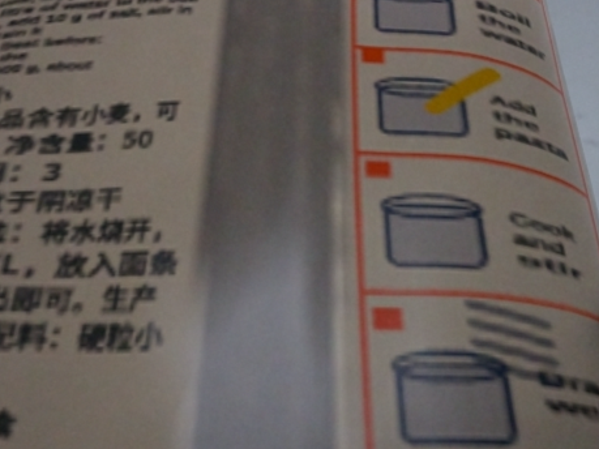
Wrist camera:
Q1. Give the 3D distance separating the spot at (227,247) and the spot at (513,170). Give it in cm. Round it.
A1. 3 cm

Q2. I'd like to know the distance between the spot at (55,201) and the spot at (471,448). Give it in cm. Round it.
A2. 4 cm

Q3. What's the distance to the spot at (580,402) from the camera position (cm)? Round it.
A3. 6 cm

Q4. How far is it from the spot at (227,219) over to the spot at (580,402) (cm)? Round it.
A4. 3 cm

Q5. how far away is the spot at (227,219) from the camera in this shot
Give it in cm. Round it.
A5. 6 cm

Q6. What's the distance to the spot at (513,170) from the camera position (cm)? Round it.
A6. 7 cm

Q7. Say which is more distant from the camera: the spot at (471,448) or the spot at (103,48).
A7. the spot at (103,48)

